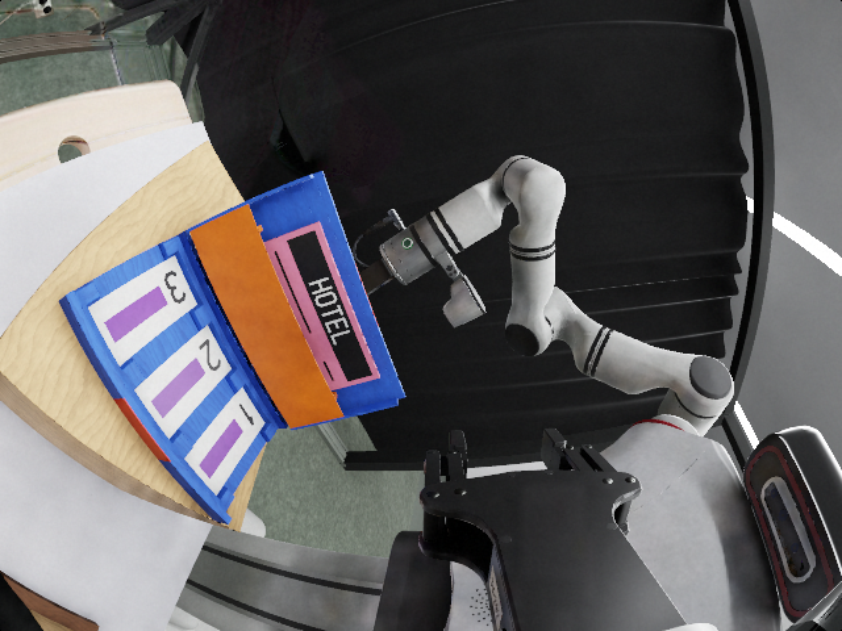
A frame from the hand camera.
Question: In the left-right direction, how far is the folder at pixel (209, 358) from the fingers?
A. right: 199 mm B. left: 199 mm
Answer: B. left: 199 mm

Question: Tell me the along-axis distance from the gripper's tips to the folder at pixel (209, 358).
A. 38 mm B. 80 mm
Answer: A. 38 mm

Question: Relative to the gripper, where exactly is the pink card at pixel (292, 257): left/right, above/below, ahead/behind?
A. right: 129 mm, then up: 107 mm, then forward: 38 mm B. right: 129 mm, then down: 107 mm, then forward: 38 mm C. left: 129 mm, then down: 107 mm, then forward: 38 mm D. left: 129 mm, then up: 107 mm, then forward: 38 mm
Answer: D. left: 129 mm, then up: 107 mm, then forward: 38 mm

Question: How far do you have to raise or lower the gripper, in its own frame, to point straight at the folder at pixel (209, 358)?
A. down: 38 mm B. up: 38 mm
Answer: B. up: 38 mm

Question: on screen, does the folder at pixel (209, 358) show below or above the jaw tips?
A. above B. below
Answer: A. above

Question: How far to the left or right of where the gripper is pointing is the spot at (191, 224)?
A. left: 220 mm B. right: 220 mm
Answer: A. left: 220 mm

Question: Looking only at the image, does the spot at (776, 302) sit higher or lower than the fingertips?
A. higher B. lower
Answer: A. higher

